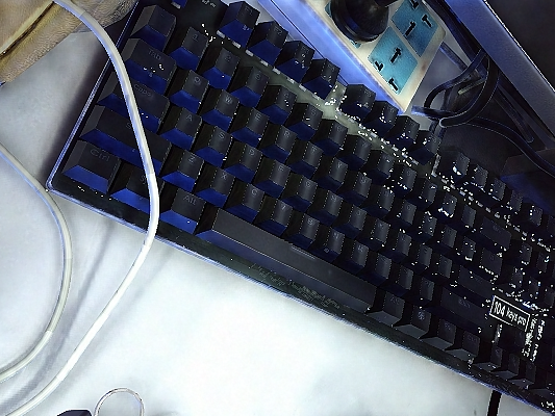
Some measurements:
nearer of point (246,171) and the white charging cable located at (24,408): white charging cable located at (24,408)
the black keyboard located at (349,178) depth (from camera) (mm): 336
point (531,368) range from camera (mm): 401
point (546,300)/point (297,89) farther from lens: point (546,300)
